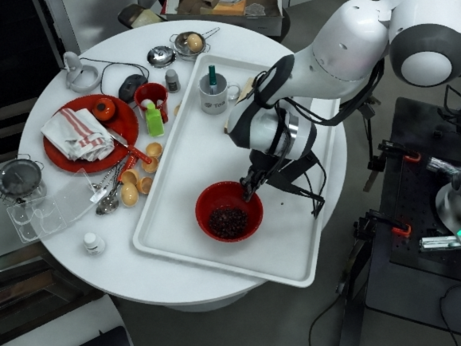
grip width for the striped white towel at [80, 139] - 10 centimeters
